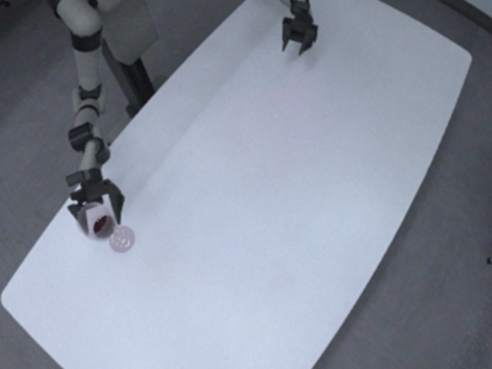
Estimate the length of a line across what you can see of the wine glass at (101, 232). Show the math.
Physical size ≈ 6.6 cm
Edge pixels: (94, 240), (115, 218)
Apparent size = sqrt((115 - 94)^2 + (240 - 218)^2) = 30 px
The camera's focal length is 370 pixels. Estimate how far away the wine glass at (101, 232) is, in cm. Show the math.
Distance = focal length * physical size / apparent size = 370 * 6.6 / 30 = 81.4 cm
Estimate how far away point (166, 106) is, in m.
1.077
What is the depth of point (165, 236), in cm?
97.2
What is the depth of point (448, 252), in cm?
155.8
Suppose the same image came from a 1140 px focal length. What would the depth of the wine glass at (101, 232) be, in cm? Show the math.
Distance = focal length * physical size / apparent size = 1140 * 6.6 / 30 = 250.8 cm
